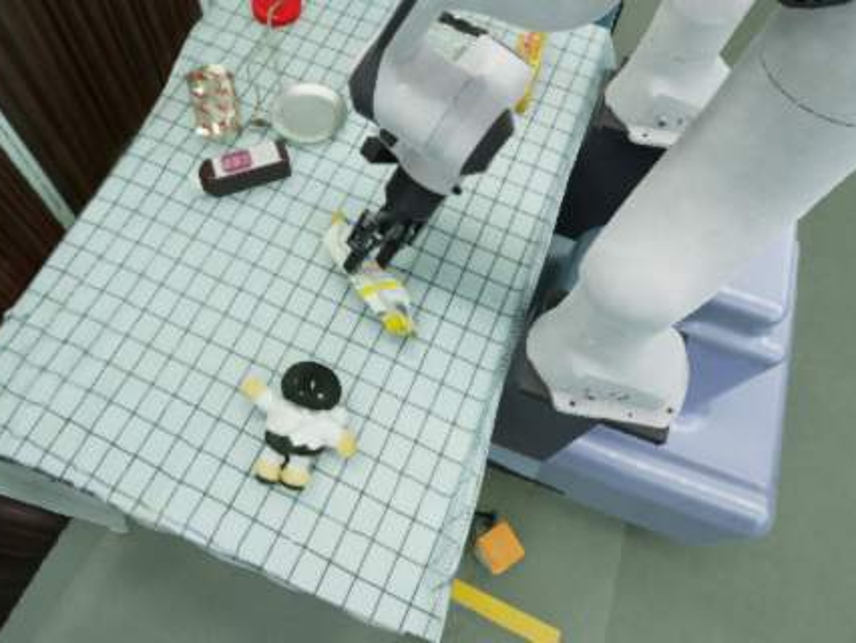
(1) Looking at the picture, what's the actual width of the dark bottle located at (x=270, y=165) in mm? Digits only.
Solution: 60
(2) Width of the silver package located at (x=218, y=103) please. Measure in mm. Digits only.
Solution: 78
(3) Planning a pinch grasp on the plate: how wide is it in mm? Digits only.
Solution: 132
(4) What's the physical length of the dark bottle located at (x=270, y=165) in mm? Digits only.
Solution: 143
